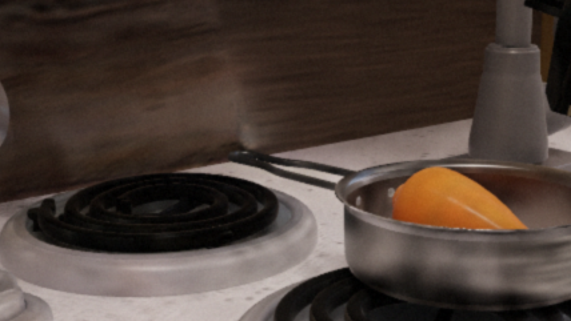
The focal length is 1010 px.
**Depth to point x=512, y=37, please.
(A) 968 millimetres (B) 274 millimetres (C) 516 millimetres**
C

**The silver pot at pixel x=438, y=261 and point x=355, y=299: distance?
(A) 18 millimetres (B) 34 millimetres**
B

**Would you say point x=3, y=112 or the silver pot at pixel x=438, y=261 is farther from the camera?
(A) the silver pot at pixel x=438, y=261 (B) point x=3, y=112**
B

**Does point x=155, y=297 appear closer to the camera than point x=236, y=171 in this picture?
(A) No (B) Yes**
B

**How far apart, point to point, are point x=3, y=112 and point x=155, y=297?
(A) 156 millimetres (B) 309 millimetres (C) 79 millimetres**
A

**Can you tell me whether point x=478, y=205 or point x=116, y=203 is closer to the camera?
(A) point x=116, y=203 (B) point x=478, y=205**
B

